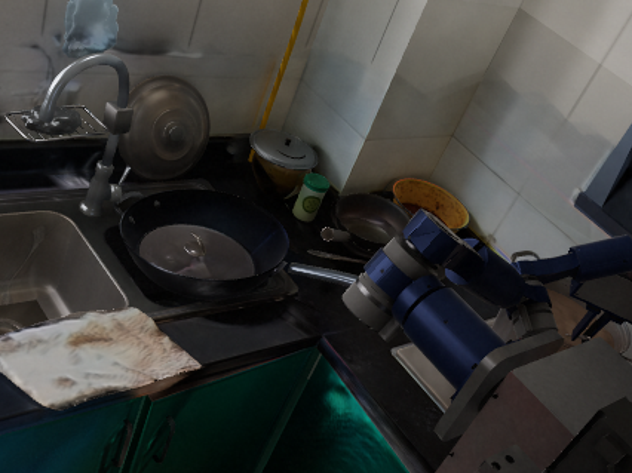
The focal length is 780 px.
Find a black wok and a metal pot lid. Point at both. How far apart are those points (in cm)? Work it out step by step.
Black wok: pixel (224, 209), depth ≈ 170.6 cm
Metal pot lid: pixel (166, 129), depth ≈ 167.1 cm
Difference in the image plane ≈ 20.6 cm
Depth difference = 170.6 - 167.1 = 3.5 cm
Straight-line distance = sqrt(difference in the image plane^2 + depth difference^2) = sqrt(20.6^2 + 3.5^2) = 20.9 cm
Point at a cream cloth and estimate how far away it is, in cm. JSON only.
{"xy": [46, 364], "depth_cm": 125.4}
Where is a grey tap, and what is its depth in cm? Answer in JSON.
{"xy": [122, 113], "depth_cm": 144.0}
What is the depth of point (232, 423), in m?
1.597
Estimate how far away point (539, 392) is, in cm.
77.4
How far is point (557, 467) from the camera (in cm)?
62.8
